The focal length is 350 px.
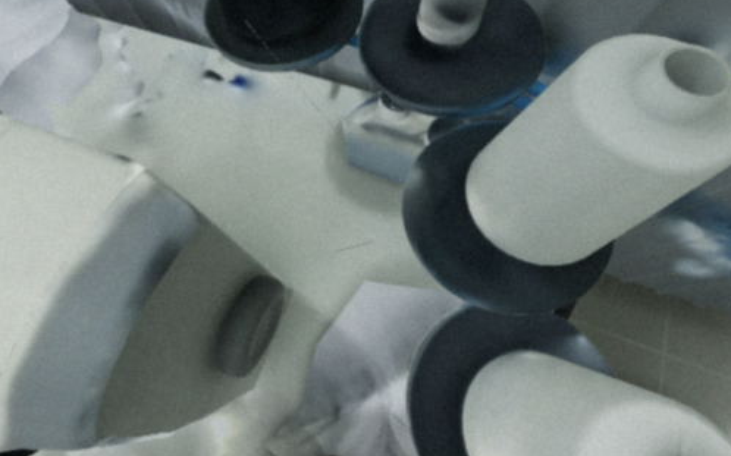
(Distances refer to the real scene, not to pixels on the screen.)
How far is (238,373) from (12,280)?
12.4cm

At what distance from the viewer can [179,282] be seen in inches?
5.43

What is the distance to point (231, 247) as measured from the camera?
0.569 feet

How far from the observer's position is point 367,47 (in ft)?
0.841

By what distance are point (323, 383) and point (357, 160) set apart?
0.224 m

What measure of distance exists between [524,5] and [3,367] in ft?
1.195

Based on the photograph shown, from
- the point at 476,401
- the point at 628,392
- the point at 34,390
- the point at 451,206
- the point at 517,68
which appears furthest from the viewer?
the point at 517,68

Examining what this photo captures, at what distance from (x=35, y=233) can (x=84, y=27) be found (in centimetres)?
50.5

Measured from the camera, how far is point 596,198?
0.139m

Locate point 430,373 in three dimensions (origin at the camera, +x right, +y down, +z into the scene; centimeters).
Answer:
(3.9, 9.0, 22.3)

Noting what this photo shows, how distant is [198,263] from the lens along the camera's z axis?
0.484 feet

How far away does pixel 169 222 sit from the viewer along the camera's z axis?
0.129 meters

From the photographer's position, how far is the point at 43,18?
1.402 feet

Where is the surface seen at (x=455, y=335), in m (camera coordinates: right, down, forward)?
(0.057, 0.068, 0.230)

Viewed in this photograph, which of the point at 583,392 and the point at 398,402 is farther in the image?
the point at 398,402

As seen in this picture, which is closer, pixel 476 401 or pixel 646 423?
pixel 646 423

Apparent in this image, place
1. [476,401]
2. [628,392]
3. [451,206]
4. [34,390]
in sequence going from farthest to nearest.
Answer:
[451,206] → [476,401] → [628,392] → [34,390]

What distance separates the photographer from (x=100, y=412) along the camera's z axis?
0.384 feet

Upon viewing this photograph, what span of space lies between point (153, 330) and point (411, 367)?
152mm

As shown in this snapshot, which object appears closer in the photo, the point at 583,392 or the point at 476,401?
the point at 583,392

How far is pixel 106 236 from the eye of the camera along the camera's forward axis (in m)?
0.120

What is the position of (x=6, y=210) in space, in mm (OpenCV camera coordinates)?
(-133, -7, 118)

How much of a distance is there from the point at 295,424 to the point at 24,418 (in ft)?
0.773
